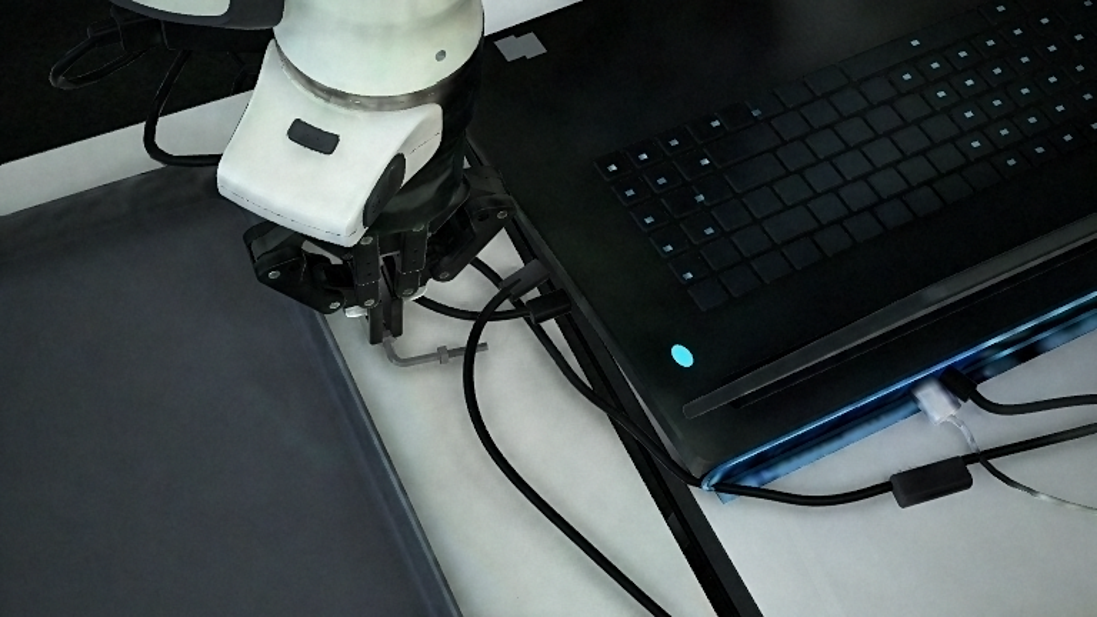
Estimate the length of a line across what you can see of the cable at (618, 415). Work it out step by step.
Physical span ≈ 11.5 cm
Endpoints: (532, 332), (690, 485)
Apparent span = √((690 − 532)² + (485 − 332)²) = 220 px
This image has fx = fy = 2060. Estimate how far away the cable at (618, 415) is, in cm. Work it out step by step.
Distance = focal length × physical span ÷ apparent span = 2060 × 11.5 ÷ 220 = 107.7 cm
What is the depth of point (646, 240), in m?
1.04
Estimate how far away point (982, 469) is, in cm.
101.1
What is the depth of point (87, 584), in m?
0.96
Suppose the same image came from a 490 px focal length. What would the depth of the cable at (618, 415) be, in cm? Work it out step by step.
Distance = focal length × physical span ÷ apparent span = 490 × 11.5 ÷ 220 = 25.6 cm
